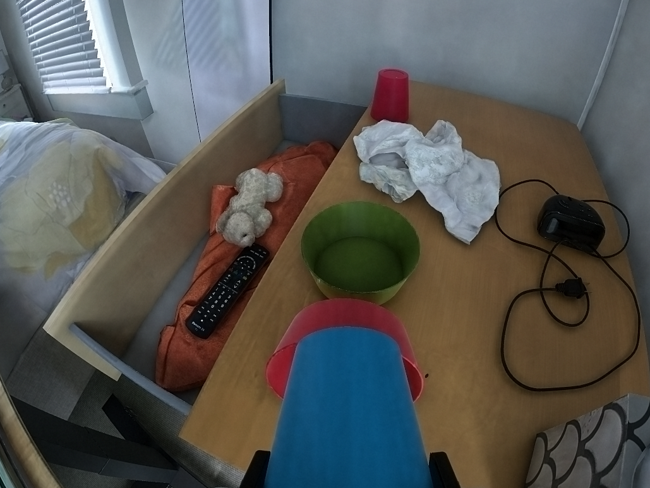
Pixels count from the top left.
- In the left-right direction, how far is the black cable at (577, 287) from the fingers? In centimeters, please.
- 26.5 centimeters to the right to line up with the black cable at (577, 287).
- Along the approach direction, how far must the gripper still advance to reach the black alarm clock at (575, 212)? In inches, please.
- Around 9.7 inches forward.
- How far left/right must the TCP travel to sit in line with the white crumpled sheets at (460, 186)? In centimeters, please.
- Estimate: 14.8 centimeters to the right.
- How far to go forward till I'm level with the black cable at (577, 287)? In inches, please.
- 7.9 inches from the fingertips.
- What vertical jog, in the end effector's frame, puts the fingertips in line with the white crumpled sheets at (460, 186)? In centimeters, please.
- The up/down offset of the white crumpled sheets at (460, 186) from the tool axis, in the tool frame, is 17.6 centimeters up.
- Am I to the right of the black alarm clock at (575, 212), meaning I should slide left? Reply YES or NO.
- NO
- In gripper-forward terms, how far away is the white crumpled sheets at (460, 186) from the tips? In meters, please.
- Approximately 0.315 meters.
